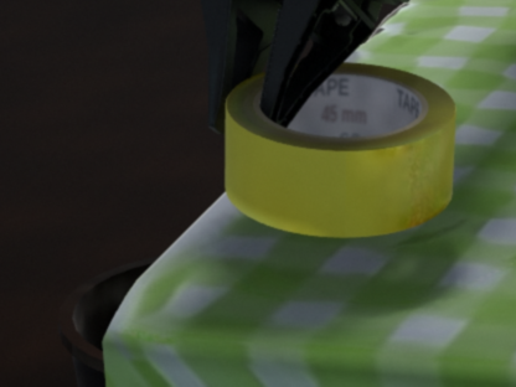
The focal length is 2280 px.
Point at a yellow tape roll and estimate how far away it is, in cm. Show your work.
Position in the image: (326, 179)
Edges: (225, 147), (453, 152)
Apparent size = sqrt((453 - 225)^2 + (152 - 147)^2) = 228 px
True size: about 10.5 cm
Distance = focal length * true size / apparent size = 2280 * 10.5 / 228 = 105.0 cm
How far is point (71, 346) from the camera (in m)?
1.720
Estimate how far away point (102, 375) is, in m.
1.706
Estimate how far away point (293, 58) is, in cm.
106.4
